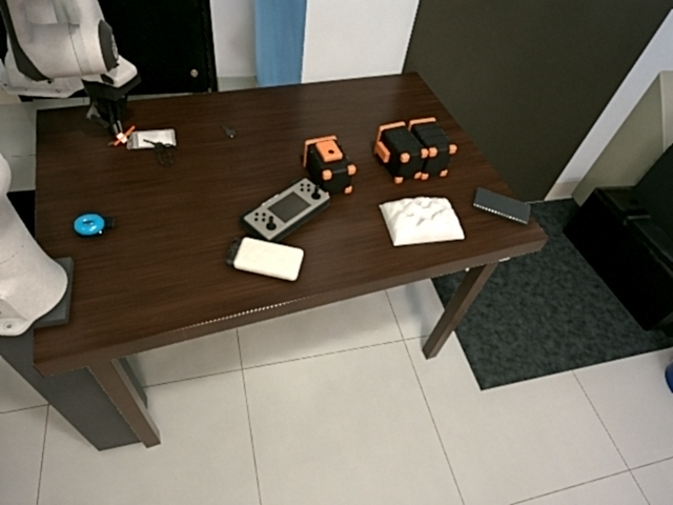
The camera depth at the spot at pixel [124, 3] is 6.9 ft.
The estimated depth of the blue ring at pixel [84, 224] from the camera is 3.1 ft.
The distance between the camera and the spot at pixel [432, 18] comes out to 4.6 ft.
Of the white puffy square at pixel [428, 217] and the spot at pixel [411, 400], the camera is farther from the spot at pixel [411, 400].
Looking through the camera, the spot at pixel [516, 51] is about 5.1 ft away.
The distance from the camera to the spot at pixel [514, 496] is 4.8 ft.
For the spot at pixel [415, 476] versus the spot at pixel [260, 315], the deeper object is the spot at pixel [415, 476].
